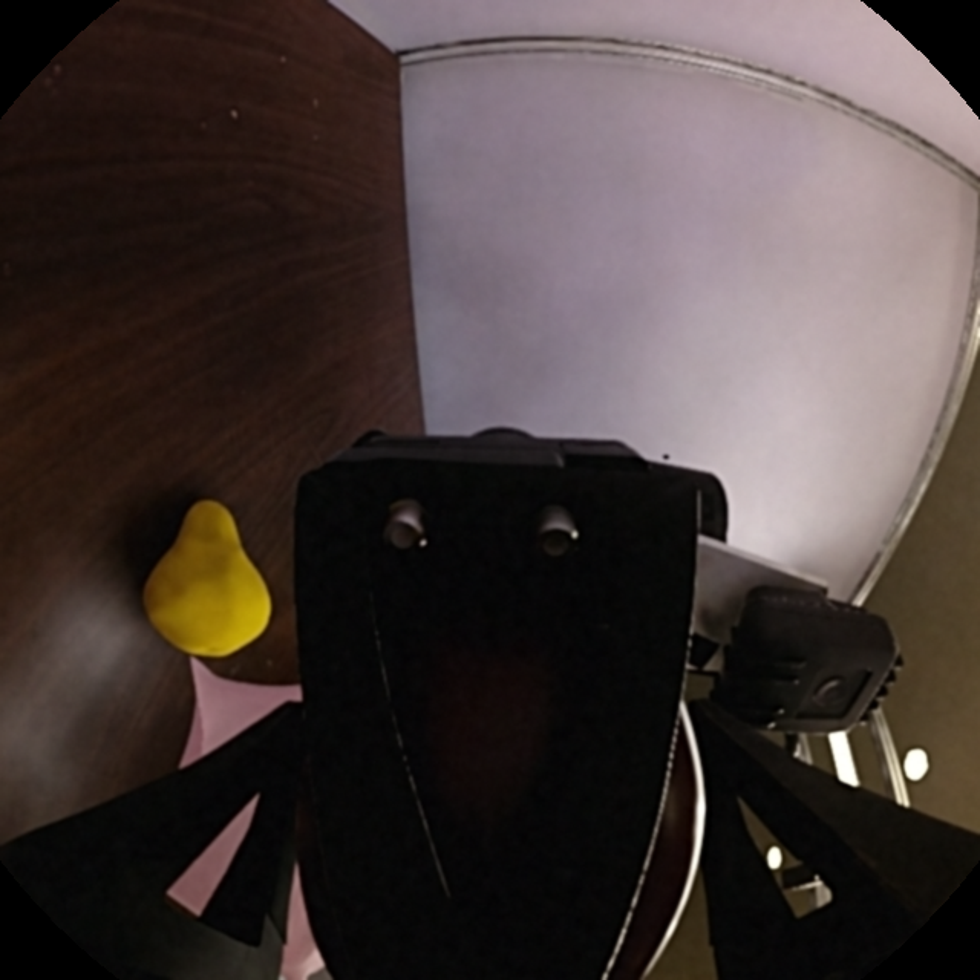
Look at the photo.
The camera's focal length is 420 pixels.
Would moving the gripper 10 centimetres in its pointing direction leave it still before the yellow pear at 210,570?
no
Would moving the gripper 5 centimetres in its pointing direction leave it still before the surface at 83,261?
yes
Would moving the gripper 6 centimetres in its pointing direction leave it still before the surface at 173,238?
yes
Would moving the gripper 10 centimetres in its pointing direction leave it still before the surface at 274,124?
yes
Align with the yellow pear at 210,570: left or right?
left
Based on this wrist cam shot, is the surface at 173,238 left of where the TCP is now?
yes
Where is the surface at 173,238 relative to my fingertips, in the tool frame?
left by 17.7 centimetres, up by 15.7 centimetres, forward by 13.3 centimetres
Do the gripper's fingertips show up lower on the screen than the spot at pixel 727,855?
no
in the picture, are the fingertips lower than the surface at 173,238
yes
